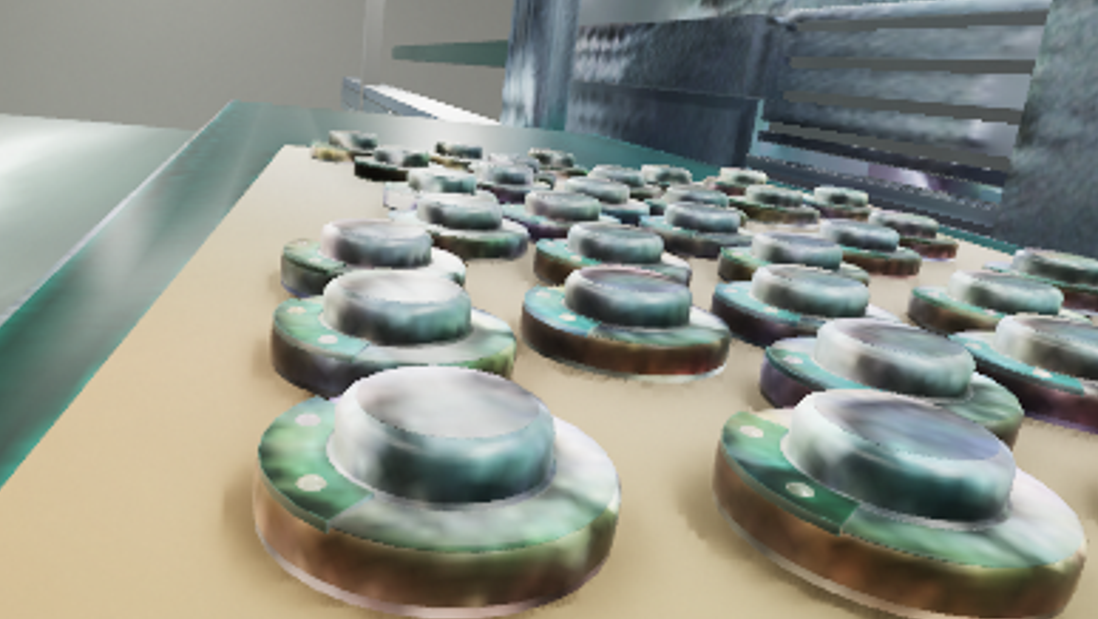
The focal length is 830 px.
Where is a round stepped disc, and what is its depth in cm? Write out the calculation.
Pixel: (452, 475)
Edges: (252, 492), (620, 492)
Apparent size = 620 − 252 = 368 px
Real size ≈ 3.1 cm
Depth = focal length × real size ÷ apparent size = 830 × 3.1 ÷ 368 = 7.0 cm
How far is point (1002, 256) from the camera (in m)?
0.28
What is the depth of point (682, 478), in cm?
9.0
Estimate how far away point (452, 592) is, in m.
0.06
